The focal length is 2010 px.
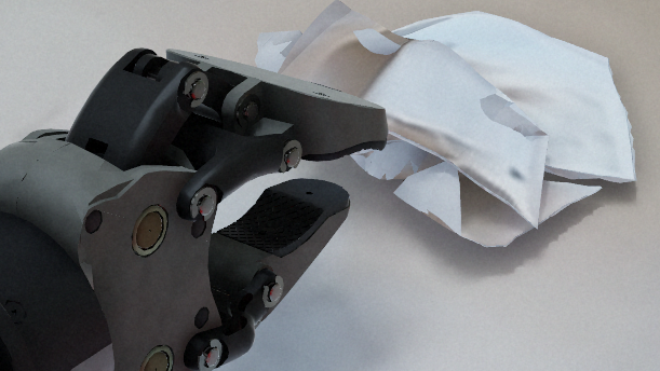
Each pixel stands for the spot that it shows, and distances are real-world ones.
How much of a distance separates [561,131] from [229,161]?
0.443 feet

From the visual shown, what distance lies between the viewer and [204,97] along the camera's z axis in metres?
0.49

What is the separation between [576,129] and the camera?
23.06 inches

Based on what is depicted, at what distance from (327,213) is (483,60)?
8.6 centimetres

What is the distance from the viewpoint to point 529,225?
1.865 feet

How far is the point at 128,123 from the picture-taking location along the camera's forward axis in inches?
18.88

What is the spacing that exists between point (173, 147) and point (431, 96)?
0.354ft

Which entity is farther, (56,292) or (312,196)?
(312,196)

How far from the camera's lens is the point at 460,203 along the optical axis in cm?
57.8

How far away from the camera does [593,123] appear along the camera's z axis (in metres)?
0.59

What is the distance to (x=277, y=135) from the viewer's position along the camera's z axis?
0.50 m

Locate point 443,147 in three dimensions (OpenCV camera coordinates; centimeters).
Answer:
(3.2, -1.1, 56.9)

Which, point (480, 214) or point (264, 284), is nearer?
point (264, 284)

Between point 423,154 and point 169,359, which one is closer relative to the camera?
point 169,359

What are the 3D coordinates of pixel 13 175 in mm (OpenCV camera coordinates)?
(-73, -2, 464)

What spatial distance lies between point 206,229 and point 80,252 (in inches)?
1.81

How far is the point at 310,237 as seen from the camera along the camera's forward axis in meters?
0.55

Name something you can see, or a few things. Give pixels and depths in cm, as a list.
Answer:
- crumpled white sheet (493, 68): 60.5 cm
